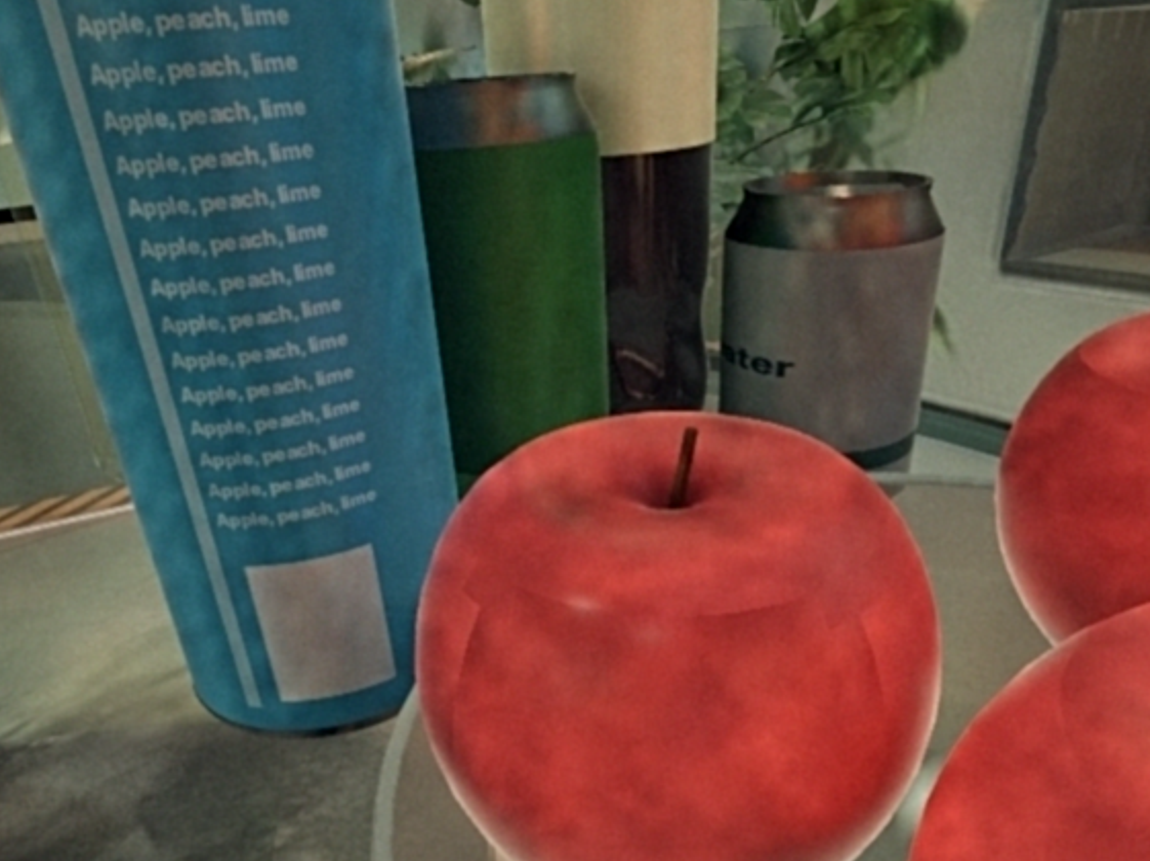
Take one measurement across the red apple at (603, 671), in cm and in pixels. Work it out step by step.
Physical size ≈ 6.7 cm
Opposite edges: (416, 671), (940, 671)
Size in pixels = 940 − 416 = 524 px
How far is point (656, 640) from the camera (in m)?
0.097
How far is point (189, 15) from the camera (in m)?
0.125
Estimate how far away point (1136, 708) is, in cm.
7.4
